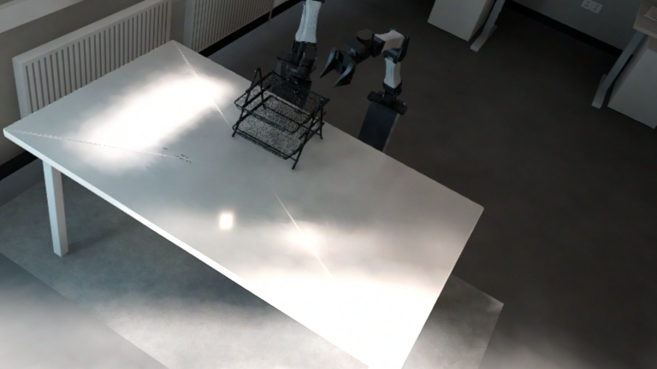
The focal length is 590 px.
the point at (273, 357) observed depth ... 8.5 ft
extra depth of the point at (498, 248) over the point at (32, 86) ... 2.3 ft
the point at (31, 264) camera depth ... 8.7 ft
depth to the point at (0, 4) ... 8.0 ft
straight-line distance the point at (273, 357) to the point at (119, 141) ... 3.7 ft
